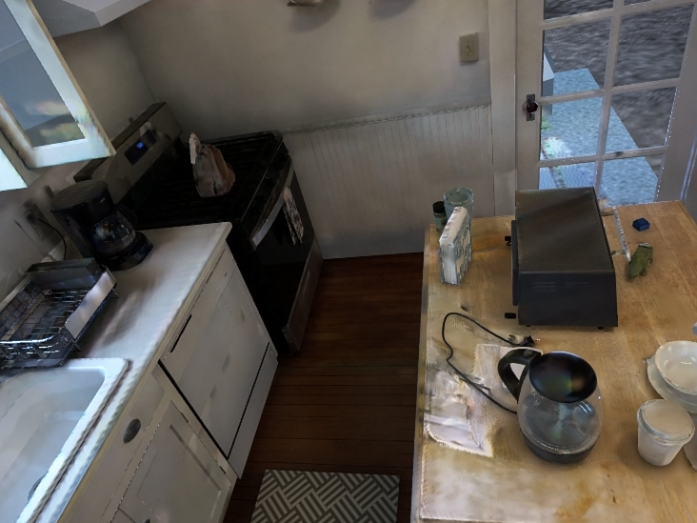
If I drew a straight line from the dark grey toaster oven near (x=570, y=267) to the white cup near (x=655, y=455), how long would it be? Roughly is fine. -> Approx. 41 centimeters.
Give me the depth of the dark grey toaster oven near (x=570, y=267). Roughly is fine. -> Approx. 111 centimeters.
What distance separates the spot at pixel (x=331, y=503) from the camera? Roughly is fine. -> Approx. 193 centimeters.
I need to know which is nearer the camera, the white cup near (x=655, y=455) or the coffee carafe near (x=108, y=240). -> The white cup.
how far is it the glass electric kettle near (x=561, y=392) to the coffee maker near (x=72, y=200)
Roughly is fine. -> Approx. 169 centimeters.
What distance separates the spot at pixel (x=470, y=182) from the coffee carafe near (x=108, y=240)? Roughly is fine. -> Approx. 184 centimeters.
